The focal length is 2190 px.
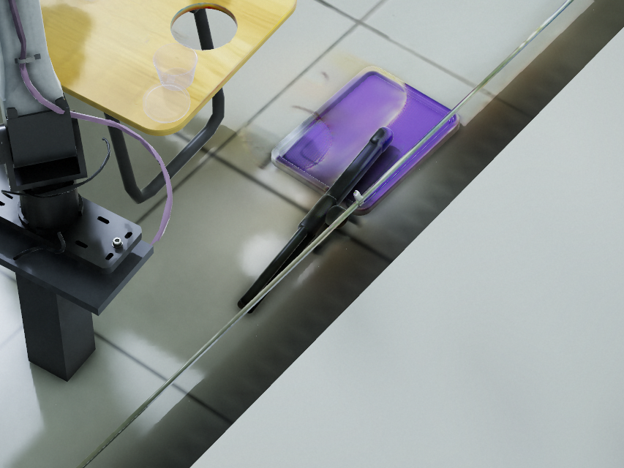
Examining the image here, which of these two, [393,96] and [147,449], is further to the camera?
[393,96]

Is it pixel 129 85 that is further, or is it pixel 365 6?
pixel 365 6

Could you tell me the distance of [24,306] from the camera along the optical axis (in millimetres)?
2457

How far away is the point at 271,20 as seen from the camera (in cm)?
259.8

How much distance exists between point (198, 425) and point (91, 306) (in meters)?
0.242

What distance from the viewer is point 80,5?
2.612m

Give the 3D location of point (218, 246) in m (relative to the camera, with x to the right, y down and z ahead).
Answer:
(-0.114, 0.015, 2.662)

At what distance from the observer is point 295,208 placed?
270.6 centimetres

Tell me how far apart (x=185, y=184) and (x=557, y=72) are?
1.722 ft

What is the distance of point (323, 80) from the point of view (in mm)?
2850

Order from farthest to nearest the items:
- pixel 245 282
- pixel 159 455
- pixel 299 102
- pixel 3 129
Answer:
1. pixel 299 102
2. pixel 245 282
3. pixel 159 455
4. pixel 3 129

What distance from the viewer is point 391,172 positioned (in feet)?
8.726

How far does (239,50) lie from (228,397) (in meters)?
0.407

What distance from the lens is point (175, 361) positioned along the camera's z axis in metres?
2.546

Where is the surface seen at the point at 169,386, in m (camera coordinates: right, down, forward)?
(-0.159, 0.170, 2.446)

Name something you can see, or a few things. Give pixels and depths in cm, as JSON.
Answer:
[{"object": "clear plastic cup", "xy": [174, 83], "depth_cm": 248.6}]

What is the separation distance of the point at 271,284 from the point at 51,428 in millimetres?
302

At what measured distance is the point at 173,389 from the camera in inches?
99.21
